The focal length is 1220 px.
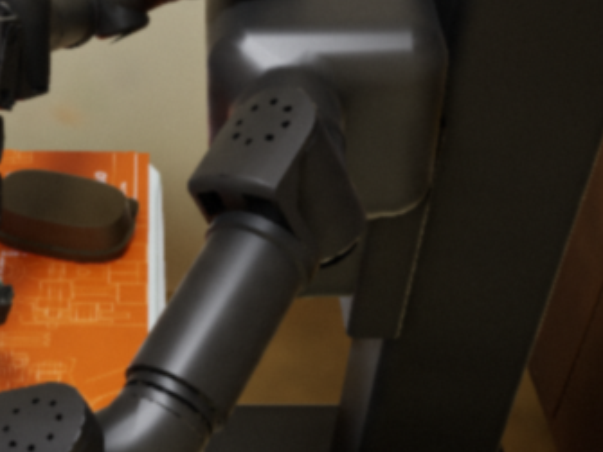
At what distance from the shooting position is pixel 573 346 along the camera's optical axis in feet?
7.415

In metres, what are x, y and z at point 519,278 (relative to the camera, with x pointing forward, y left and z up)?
(1.338, -0.236, -0.057)

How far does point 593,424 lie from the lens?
7.126ft

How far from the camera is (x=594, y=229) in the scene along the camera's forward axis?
7.107 feet

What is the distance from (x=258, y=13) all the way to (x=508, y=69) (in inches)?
9.68

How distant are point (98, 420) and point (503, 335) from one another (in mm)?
659

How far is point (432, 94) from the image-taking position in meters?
1.104

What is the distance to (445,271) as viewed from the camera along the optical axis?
1.320 meters

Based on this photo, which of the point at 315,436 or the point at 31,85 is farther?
the point at 315,436

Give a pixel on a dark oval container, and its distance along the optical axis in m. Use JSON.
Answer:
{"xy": [56, 211], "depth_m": 1.550}

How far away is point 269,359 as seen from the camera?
2.479 m

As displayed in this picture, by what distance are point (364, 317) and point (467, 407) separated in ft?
0.755

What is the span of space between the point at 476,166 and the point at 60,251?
1.934ft

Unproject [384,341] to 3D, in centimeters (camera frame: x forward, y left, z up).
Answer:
(139.3, -9.4, -13.1)

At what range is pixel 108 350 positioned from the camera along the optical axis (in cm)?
145.5

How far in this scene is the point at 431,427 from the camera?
1.491 meters
